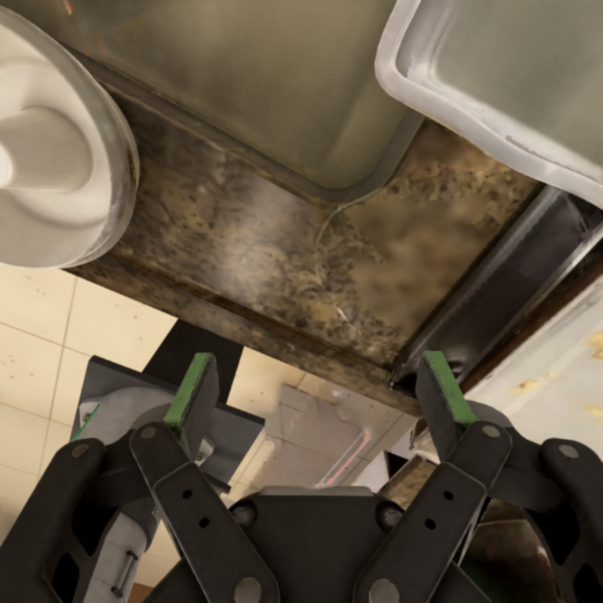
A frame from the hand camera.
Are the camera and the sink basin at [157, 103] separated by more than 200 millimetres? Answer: Yes.
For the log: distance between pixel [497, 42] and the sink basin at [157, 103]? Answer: Close to 300 millimetres.
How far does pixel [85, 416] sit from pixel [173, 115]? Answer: The distance is about 392 millimetres.
